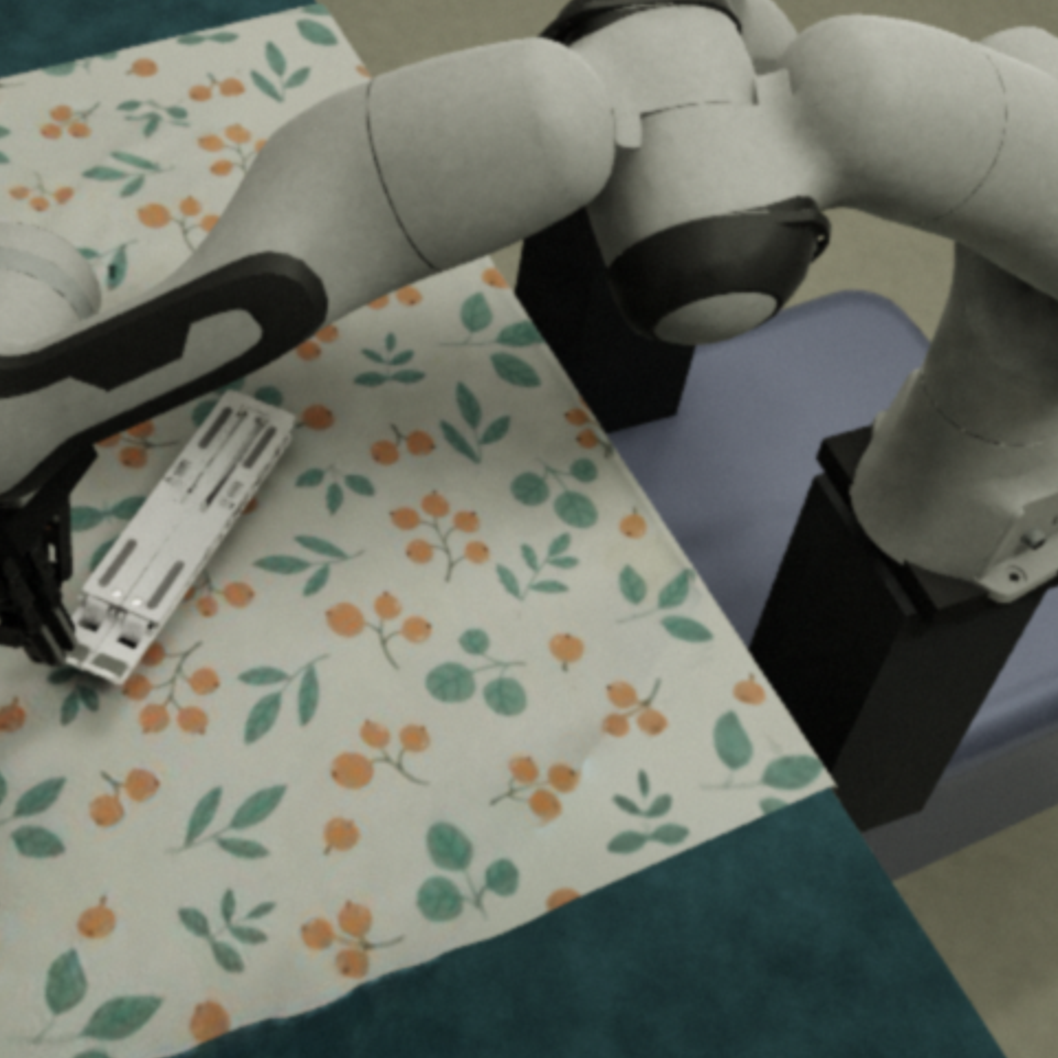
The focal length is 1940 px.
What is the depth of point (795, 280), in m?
1.037
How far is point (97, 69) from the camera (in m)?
1.754
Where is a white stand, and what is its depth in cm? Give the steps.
Location: (152, 546)
Edge pixels: (138, 510), (208, 559)
Span in pixels = sqrt((208 - 138)^2 + (559 - 510)^2) = 85 px
True span ≈ 6.1 cm
Distance from the camera = focal length * true span / span in pixels = 1940 * 6.1 / 85 = 139.2 cm
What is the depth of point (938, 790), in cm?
186.1
